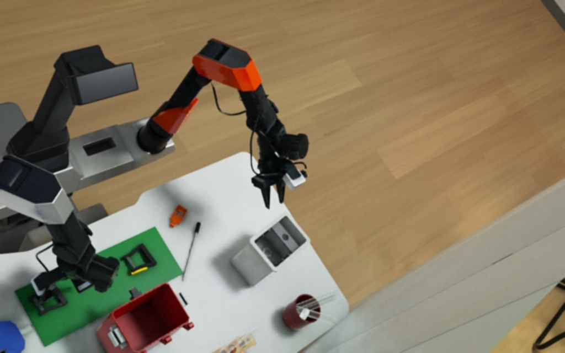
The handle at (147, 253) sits 5.8 feet from the camera.
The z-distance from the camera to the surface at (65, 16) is 9.7 feet.
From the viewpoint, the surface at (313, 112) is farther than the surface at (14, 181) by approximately 7.1 feet.
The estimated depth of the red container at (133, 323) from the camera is 5.5 feet.
